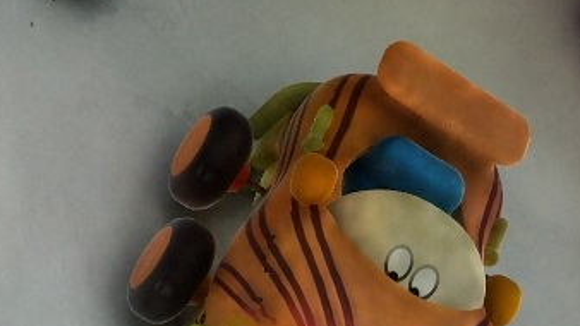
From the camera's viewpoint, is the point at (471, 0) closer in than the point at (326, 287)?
no
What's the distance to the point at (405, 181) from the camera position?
About 862 millimeters.
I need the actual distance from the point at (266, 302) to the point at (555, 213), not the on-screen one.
~173 millimeters
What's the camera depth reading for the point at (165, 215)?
881 millimeters.
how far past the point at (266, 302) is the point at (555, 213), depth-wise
Roughly 150 millimeters.
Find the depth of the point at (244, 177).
Looks like 879 millimeters.
